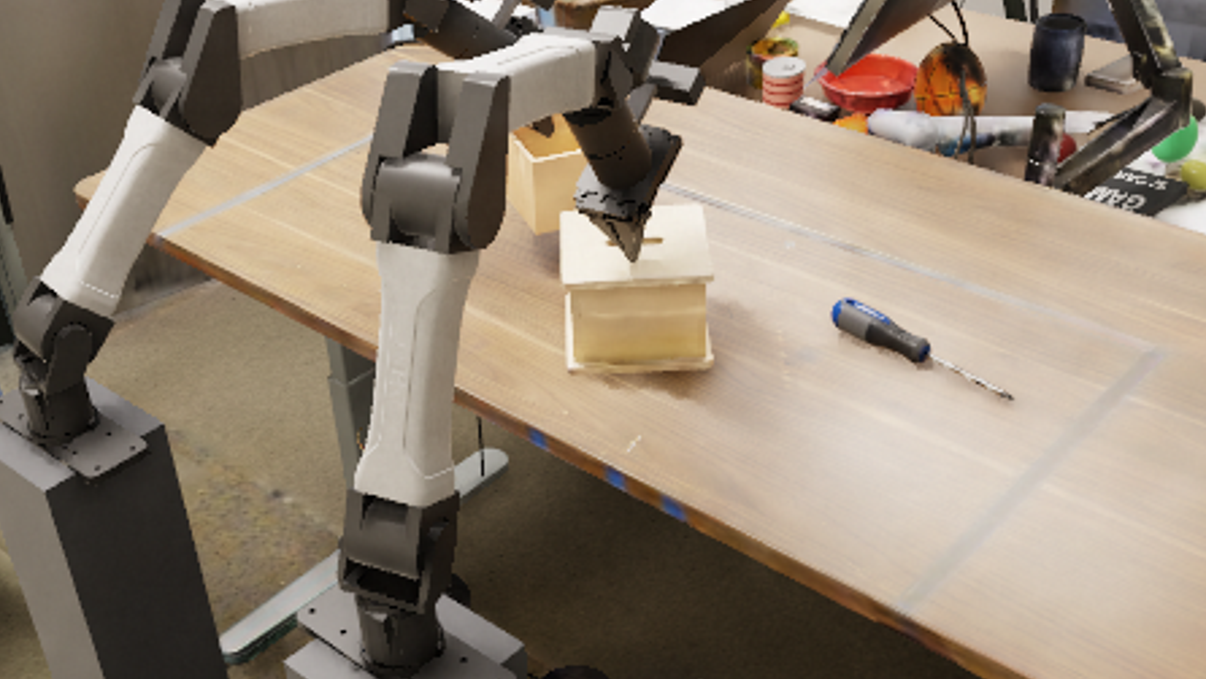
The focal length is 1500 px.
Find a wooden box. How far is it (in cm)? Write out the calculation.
Position in the image: (663, 336)
Edges: (568, 294), (705, 286)
Size in the image = sqrt((705 - 568)^2 + (294 - 286)^2) = 137 px
Real size: about 13.6 cm
Depth = focal length * real size / size in the image = 1500 * 13.6 / 137 = 148.9 cm
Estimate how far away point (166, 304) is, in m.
3.432
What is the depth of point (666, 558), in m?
2.606
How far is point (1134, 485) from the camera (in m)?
1.335
